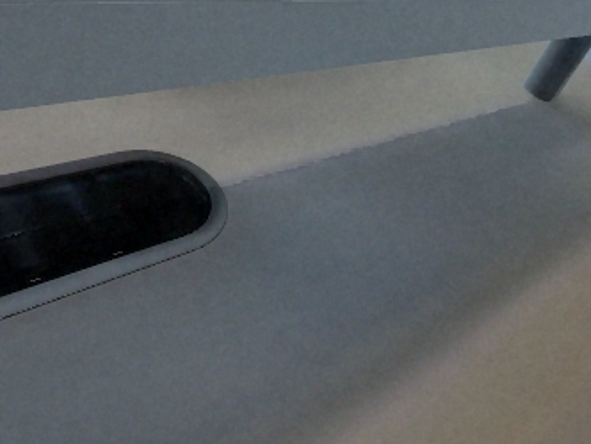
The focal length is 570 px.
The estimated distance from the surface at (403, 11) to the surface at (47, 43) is 7 inches.
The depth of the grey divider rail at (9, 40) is 7 inches.
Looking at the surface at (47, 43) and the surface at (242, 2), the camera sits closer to the surface at (47, 43).
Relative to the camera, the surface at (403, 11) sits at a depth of 11 inches.
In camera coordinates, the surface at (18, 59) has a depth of 7 inches.
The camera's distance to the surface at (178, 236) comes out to 11 inches.
